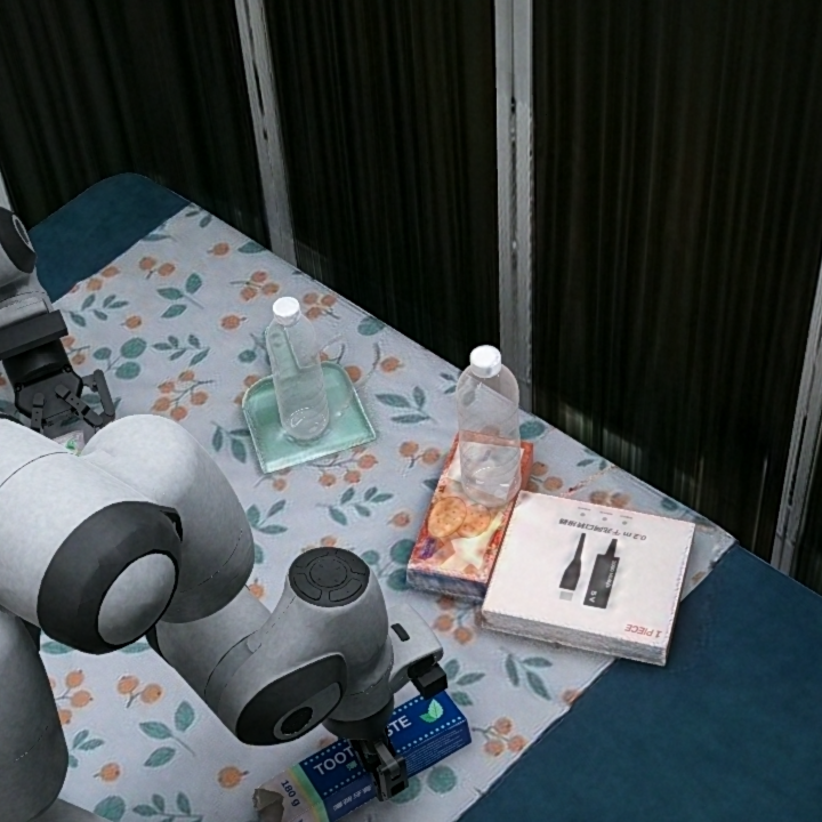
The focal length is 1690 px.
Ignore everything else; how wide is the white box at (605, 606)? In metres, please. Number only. 0.20
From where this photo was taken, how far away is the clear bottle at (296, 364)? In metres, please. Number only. 1.89
